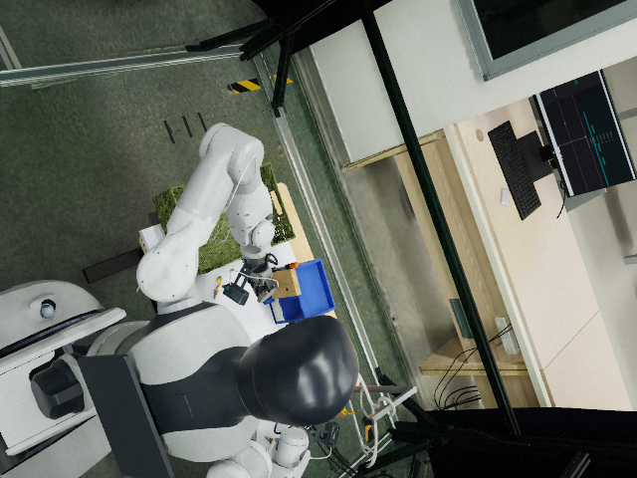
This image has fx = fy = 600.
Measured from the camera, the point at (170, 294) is 122 cm away.
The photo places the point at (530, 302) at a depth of 280 cm.
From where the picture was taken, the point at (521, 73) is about 238 cm away.
